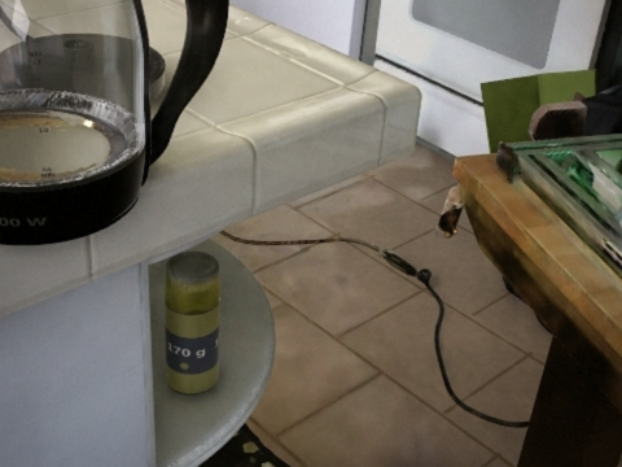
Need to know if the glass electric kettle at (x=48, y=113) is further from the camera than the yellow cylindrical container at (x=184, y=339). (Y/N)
N.
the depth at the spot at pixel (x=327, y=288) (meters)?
2.16
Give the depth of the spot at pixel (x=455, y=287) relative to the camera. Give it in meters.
2.20
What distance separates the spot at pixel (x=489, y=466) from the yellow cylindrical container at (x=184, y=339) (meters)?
0.99
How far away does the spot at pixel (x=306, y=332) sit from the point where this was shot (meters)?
2.01
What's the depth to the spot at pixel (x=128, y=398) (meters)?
0.77
